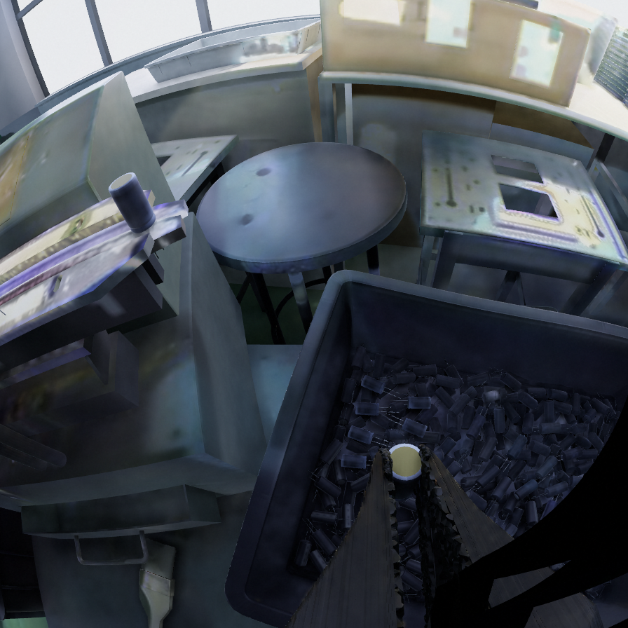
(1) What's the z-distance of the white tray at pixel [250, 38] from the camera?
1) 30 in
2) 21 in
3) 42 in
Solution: 2
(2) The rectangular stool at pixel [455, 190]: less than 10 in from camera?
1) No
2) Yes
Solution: 1
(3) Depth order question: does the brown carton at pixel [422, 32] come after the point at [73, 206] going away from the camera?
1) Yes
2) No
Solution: 1
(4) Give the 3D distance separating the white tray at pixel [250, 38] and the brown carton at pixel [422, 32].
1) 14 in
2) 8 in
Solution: 1
